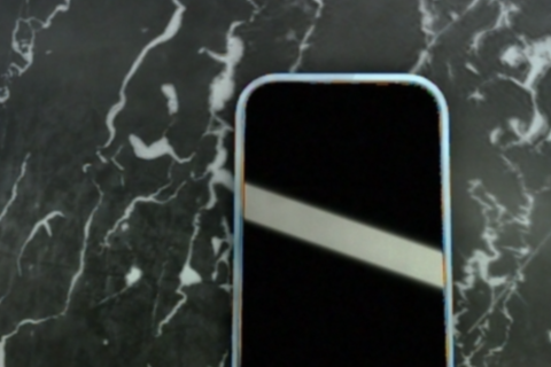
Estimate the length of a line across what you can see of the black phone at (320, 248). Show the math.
Physical size ≈ 7.0 cm
Endpoints: (240, 248), (445, 248)
Size in the image = 445 − 240 = 205 px
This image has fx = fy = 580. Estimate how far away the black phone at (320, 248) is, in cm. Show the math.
Distance = focal length × physical size / size in the image = 580 × 7.0 / 205 = 19.8 cm
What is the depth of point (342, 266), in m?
0.20
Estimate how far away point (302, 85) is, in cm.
20.4
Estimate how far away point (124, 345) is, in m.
0.21
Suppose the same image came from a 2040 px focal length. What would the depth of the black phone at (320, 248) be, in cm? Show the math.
Distance = focal length × physical size / size in the image = 2040 × 7.0 / 205 = 69.7 cm
